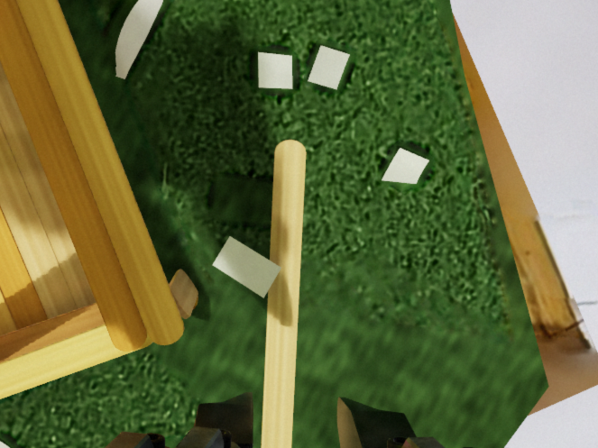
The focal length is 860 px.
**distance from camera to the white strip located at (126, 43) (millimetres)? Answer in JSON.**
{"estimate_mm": 255}

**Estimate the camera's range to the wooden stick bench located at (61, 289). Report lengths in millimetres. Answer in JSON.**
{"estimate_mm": 259}

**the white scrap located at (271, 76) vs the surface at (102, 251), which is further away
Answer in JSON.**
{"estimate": "white scrap located at (271, 76)"}

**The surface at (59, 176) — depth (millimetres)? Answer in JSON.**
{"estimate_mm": 221}

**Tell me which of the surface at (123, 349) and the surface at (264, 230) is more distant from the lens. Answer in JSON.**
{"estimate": "surface at (264, 230)"}

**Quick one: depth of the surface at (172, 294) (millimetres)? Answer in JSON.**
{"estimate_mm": 225}

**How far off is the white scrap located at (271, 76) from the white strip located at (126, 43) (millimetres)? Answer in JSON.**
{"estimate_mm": 44}

